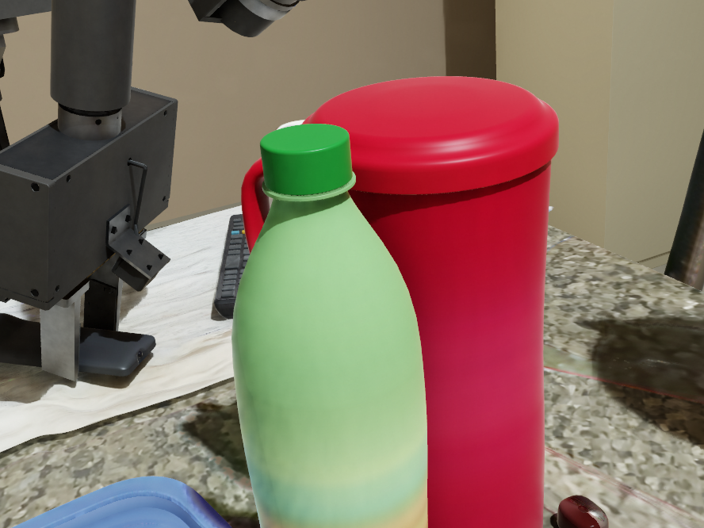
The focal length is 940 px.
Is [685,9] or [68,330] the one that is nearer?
[68,330]

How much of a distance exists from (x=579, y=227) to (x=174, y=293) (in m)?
1.749

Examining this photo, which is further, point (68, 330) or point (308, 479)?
point (68, 330)

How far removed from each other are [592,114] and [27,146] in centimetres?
183.6

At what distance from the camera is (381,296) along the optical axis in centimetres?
31.8

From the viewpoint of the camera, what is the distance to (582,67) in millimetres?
2179

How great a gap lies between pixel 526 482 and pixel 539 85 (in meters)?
2.020

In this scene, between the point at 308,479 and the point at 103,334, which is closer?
the point at 308,479

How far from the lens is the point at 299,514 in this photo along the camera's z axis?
340mm

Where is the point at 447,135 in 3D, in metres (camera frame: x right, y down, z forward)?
(0.036, -0.048, 0.354)

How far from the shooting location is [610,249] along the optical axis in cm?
229.4

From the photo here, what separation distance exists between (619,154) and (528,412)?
188.3cm

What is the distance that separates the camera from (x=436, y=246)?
366 millimetres

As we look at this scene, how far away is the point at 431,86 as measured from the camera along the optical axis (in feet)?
1.351

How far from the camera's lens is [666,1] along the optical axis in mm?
2095

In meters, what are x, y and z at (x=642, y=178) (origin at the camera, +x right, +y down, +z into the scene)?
(0.696, -0.204, 2.258)

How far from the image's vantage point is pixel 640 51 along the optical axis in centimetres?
211.2

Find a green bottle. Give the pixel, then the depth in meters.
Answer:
(323, 387), 0.315 meters
